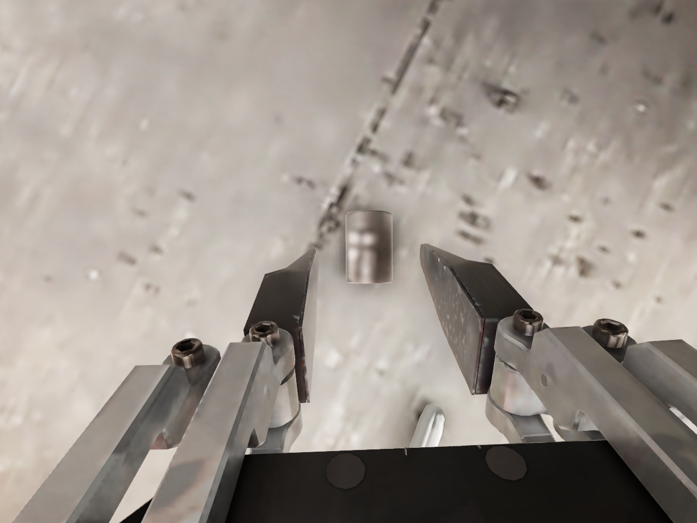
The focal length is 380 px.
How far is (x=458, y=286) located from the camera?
0.092 meters

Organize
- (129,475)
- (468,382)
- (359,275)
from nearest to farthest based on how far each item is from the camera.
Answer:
(129,475), (468,382), (359,275)

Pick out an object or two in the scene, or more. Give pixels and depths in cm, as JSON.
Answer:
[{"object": "small metal cylinder", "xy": [360, 259], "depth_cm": 13.0}]

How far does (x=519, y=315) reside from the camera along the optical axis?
0.229 feet

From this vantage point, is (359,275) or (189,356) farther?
(359,275)

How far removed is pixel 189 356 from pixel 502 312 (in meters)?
0.061

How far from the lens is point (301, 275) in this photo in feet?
0.323

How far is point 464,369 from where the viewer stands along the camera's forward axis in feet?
0.295

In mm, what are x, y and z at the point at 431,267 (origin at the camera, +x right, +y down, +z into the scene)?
(26, 2, 119)

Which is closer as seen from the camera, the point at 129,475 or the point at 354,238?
the point at 129,475

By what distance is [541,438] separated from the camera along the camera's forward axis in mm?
69

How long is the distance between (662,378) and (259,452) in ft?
0.212

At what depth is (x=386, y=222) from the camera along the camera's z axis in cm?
13.1

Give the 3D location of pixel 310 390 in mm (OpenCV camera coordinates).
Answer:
(-9, 30, 87)

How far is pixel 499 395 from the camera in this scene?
0.244 feet

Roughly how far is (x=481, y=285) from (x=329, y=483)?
0.061 meters

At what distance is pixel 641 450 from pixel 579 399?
0.011m

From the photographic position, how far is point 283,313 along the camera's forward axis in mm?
82
